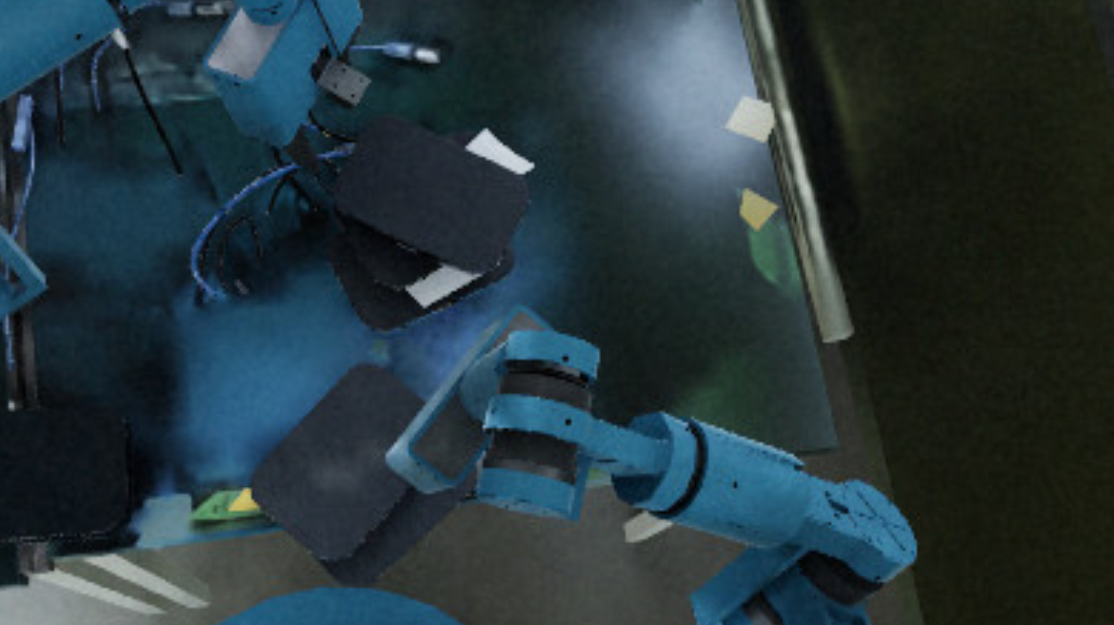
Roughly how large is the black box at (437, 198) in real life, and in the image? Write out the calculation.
Physical size ≈ 16.3 cm
Opposite edges: (348, 157), (511, 233)
Size in the image = √((511 - 348)² + (233 - 157)²) = 180 px
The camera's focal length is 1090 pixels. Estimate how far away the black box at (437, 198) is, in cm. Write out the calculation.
Distance from the camera = focal length × physical size / size in the image = 1090 × 16.3 / 180 = 98.7 cm
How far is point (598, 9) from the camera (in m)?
1.168
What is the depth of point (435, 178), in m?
0.995
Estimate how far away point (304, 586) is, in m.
1.720
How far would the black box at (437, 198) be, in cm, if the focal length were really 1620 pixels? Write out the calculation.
Distance from the camera = focal length × physical size / size in the image = 1620 × 16.3 / 180 = 146.7 cm
